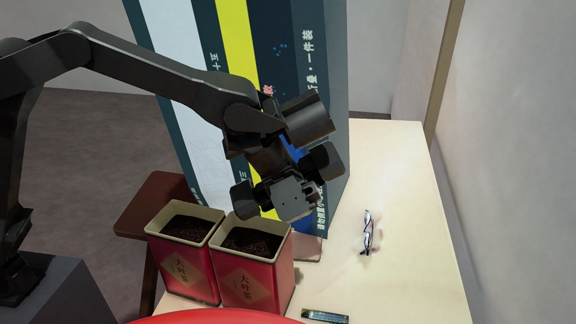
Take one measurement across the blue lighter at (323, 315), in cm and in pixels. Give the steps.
Real size: about 9.0 cm
Edge pixels: (301, 312), (348, 320)
Size in pixels = sqrt((348 - 301)^2 + (320 - 312)^2) = 48 px
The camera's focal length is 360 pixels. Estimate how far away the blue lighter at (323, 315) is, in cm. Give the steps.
Distance = focal length * real size / size in pixels = 360 * 9.0 / 48 = 67.5 cm
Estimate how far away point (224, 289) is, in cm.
66.9
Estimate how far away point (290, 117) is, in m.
0.47
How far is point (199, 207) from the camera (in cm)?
69.9
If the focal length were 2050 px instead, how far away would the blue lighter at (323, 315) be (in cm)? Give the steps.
Distance = focal length * real size / size in pixels = 2050 * 9.0 / 48 = 384.4 cm
